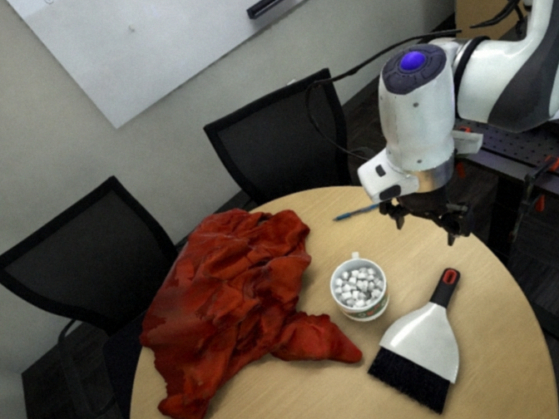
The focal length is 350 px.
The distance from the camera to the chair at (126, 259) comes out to 49.1 in.
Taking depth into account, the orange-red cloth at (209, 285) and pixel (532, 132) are 34.4 in apart.
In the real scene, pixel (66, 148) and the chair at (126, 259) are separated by 24.1 in, point to point.
